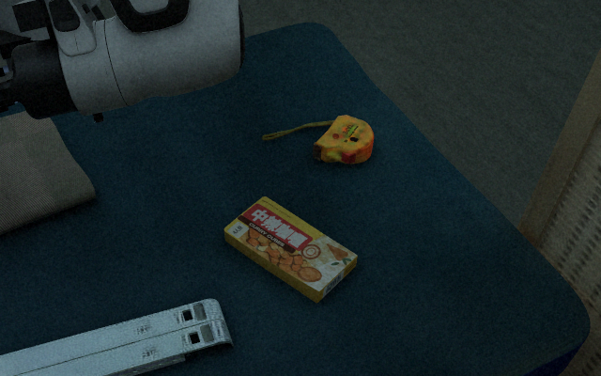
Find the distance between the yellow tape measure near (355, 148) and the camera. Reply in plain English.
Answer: Estimated at 105.9 cm.
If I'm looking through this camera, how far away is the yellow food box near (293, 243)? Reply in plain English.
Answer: About 95.3 cm from the camera.
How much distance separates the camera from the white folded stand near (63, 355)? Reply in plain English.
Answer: That's 83.4 cm.
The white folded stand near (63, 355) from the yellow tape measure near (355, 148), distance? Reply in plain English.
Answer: They're about 46.5 cm apart.
